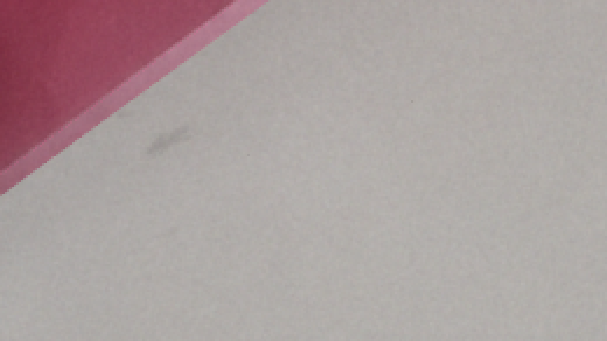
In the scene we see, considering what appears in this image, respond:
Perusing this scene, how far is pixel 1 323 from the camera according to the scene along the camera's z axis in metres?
0.301

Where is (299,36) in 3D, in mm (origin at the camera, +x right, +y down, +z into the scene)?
(-1, -27, 282)

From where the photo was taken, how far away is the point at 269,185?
301mm

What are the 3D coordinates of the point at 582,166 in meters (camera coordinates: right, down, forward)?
(0.066, -0.001, 0.326)

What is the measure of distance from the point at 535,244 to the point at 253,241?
7.3cm

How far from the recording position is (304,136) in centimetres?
29.7

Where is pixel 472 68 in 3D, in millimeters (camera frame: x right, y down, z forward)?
(37, -22, 300)

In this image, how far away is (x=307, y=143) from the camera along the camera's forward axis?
298 millimetres

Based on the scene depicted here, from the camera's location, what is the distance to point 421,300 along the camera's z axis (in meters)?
0.335

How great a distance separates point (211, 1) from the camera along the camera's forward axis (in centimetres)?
18.7

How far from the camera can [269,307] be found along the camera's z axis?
0.321 meters

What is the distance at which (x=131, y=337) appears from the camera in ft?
1.031

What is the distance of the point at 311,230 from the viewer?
0.312 metres
